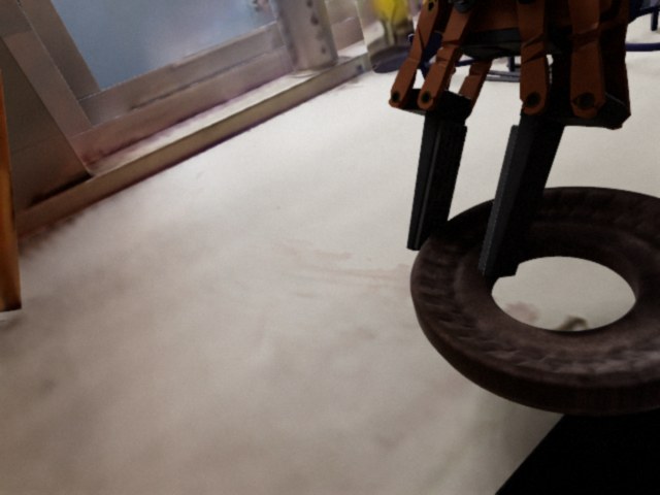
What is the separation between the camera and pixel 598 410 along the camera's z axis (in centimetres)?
13.9

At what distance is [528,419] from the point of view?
0.201 meters

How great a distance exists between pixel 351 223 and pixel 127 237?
291 millimetres

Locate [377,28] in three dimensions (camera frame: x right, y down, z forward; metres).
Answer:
(0.082, -0.377, 0.760)

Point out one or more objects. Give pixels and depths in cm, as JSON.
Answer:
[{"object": "tumbler", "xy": [309, 48], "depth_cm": 82.1}]

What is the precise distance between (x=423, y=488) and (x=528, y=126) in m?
0.156

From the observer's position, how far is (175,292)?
387 mm

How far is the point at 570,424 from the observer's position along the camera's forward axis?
0.186 m

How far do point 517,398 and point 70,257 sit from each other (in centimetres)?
53.2

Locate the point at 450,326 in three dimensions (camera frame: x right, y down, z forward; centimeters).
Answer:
(4.6, 3.0, 17.0)

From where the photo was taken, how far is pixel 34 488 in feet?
0.830

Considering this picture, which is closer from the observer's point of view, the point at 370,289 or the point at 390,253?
the point at 370,289

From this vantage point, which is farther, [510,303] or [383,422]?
[510,303]

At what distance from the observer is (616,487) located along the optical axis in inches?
6.40

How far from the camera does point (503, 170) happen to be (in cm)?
18.3

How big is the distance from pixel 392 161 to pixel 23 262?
1.567 ft

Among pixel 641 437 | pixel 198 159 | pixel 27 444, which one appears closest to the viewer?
pixel 641 437

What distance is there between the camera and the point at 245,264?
391 millimetres
